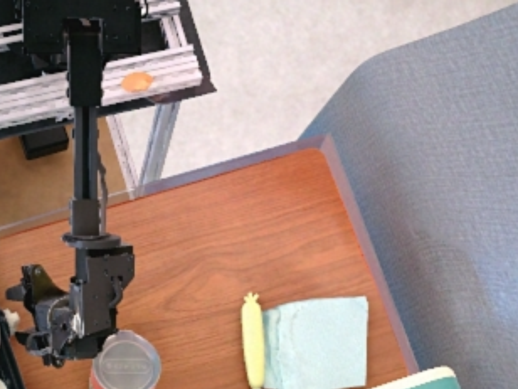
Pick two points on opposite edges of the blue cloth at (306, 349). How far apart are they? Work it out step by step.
Physical span ≈ 10.8 cm
Opposite edges: (264, 350), (366, 348)
Span in pixels = √((366 - 264)² + (350 - 348)²) = 102 px
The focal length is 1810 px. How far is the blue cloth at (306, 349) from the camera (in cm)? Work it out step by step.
Distance from the camera = focal length × physical span / span in pixels = 1810 × 10.8 / 102 = 191.6 cm
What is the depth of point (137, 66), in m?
1.948
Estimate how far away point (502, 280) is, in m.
1.907
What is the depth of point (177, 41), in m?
1.986
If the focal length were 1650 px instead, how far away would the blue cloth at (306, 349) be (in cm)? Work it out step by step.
Distance from the camera = focal length × physical span / span in pixels = 1650 × 10.8 / 102 = 174.7 cm
